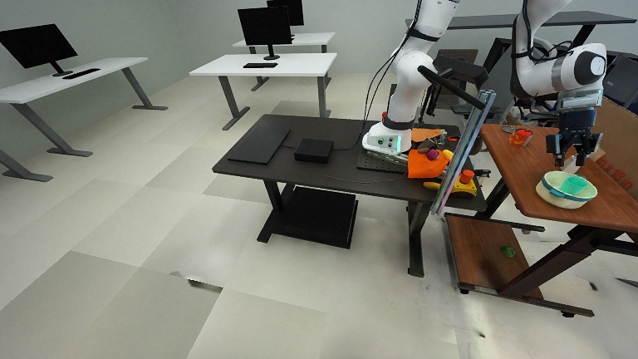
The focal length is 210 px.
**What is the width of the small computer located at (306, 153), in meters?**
0.179 m

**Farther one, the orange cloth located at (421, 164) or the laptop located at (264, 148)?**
the laptop

